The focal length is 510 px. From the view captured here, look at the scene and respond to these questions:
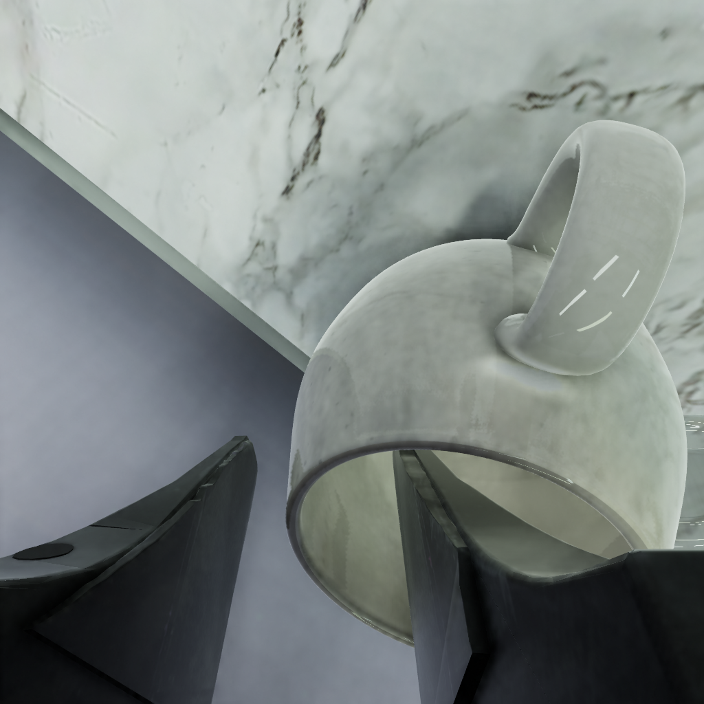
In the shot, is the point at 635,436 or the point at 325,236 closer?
the point at 635,436

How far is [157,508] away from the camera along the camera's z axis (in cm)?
9.2

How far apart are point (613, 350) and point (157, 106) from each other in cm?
15.4

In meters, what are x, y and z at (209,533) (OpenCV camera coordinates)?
(-0.030, 0.038, 0.106)

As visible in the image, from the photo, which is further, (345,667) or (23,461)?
(345,667)

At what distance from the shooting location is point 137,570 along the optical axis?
73mm

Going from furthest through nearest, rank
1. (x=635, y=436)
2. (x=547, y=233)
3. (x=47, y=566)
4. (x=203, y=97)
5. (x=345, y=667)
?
1. (x=345, y=667)
2. (x=203, y=97)
3. (x=547, y=233)
4. (x=635, y=436)
5. (x=47, y=566)

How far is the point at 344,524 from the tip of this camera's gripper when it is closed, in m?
0.032

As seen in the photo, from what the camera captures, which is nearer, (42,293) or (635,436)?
(635,436)

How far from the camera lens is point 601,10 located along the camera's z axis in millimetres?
118

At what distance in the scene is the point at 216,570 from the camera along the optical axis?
0.369 ft

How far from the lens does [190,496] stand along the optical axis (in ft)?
0.325

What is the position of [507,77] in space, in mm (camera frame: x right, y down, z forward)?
(40, -71, 131)

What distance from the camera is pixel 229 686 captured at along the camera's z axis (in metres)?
0.165

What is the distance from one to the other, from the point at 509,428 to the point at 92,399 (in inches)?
6.28

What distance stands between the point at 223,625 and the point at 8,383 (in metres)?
0.117

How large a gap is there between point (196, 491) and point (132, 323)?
13.6 cm

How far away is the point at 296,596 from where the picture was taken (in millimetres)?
195

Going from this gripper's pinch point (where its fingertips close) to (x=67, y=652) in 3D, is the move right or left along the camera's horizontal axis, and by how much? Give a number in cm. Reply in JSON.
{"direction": "left", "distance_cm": 2.5}

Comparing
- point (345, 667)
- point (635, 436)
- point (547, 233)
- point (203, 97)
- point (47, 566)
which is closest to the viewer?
point (47, 566)

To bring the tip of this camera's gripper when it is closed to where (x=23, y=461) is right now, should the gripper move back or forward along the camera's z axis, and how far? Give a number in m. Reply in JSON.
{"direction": "forward", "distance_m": 0.022}

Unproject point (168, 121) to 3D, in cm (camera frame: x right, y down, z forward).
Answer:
(-5.9, -7.4, 16.4)

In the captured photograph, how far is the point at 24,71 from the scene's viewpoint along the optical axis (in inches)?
6.63

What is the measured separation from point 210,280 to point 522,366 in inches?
6.08

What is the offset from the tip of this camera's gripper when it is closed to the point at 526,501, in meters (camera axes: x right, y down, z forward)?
(0.067, 0.030, 0.031)

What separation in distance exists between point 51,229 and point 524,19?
0.197 metres

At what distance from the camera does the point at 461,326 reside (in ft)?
0.339
